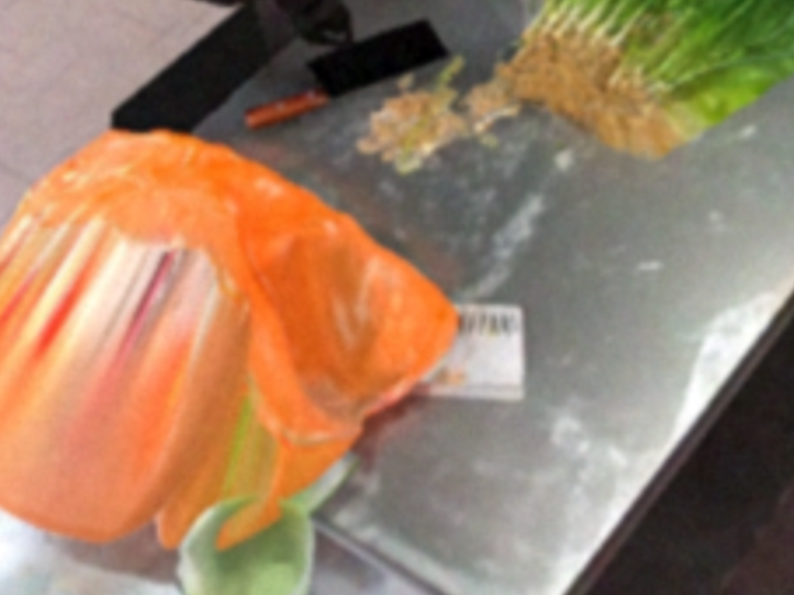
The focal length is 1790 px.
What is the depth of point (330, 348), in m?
2.054
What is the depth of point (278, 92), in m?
2.374
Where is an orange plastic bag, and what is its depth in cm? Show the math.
Location: (78, 344)
Edges: (84, 538), (287, 182)
Apparent size = √((287 - 84)² + (538 - 182)²) = 410 px
True size ≈ 46.4 cm
Depth = focal length · true size / apparent size = 1790 · 46.4 / 410 = 202.6 cm
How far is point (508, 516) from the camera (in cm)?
191.2
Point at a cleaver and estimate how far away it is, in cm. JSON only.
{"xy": [390, 47], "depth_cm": 241.7}
